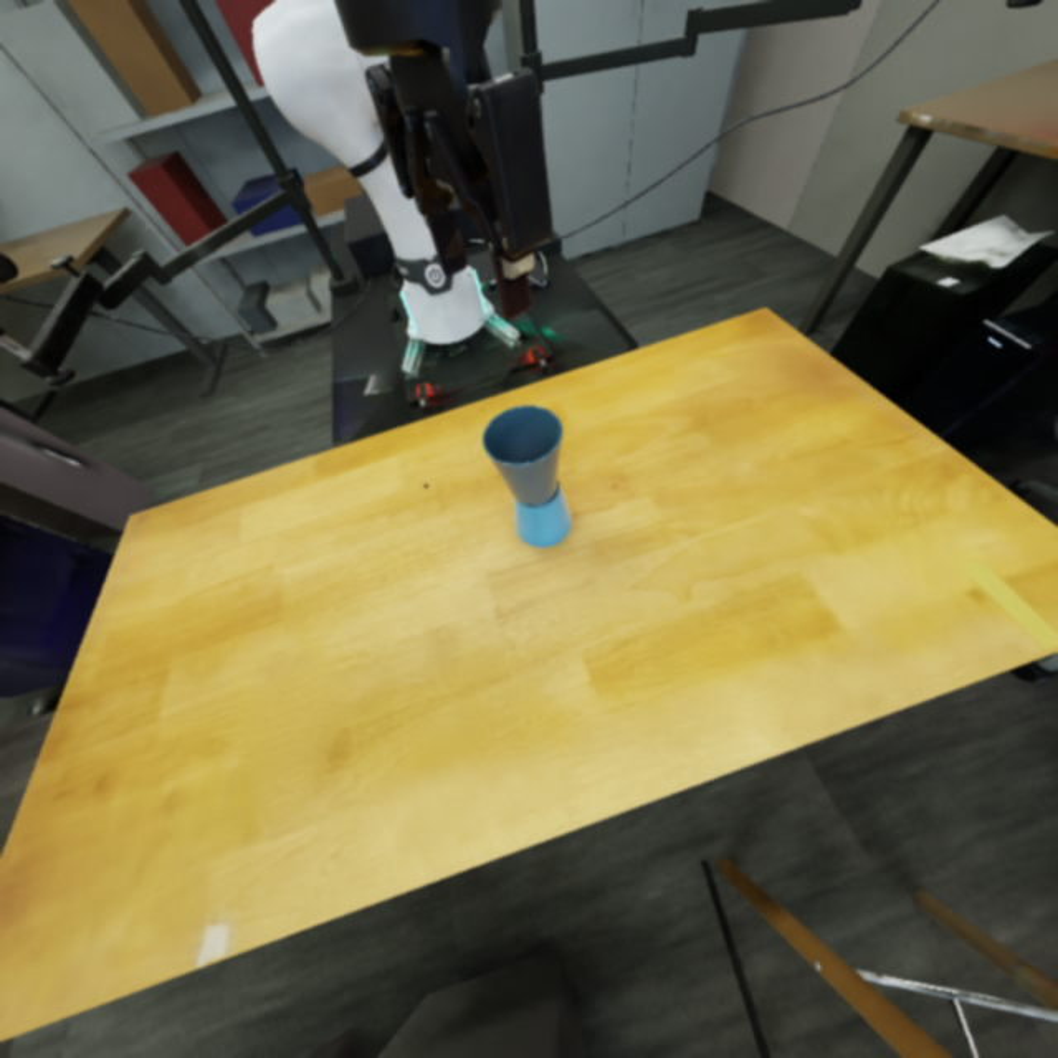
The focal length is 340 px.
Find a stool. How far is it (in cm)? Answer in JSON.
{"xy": [890, 1022], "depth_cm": 43.7}
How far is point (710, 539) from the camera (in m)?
0.424
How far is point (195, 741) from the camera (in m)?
0.392
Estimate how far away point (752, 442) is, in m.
0.486
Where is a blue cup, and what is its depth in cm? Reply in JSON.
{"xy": [551, 523], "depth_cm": 41.3}
